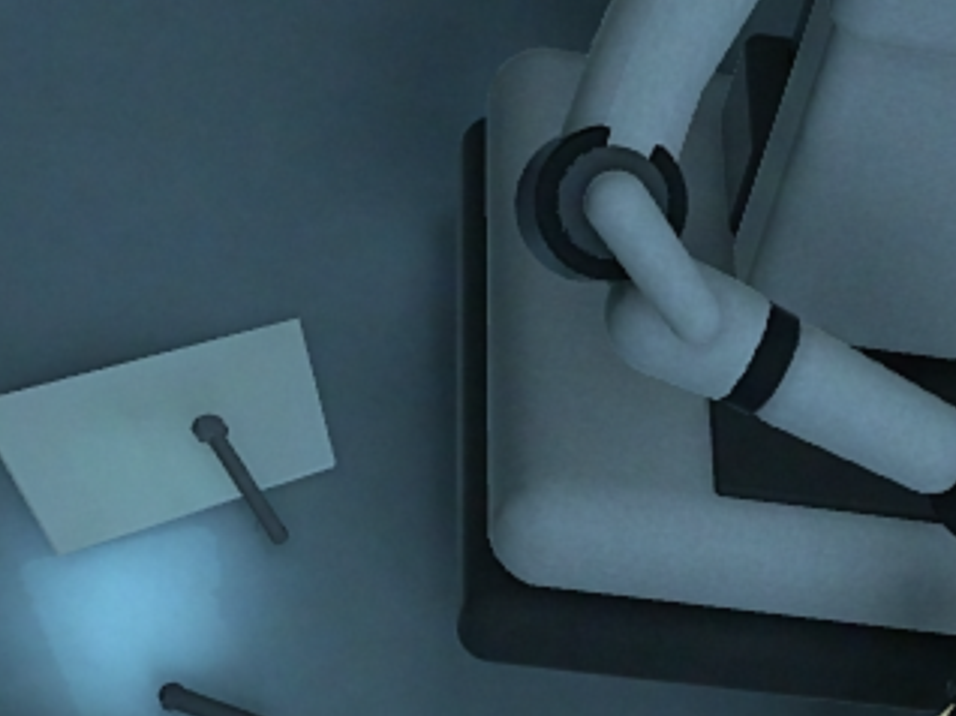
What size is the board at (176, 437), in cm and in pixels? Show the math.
Physical size ≈ 23.2 cm
Opposite edges: (12, 480), (318, 400)
Size in pixels = √((318 − 12)² + (480 − 400)²) = 316 px
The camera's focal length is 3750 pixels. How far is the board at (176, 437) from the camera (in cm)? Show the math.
Distance from the camera = focal length × physical size / size in pixels = 3750 × 23.2 / 316 = 275.3 cm
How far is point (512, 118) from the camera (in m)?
2.633
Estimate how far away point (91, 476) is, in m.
2.569
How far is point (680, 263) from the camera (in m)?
2.082
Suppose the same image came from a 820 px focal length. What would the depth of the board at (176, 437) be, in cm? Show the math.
Distance from the camera = focal length × physical size / size in pixels = 820 × 23.2 / 316 = 60.2 cm
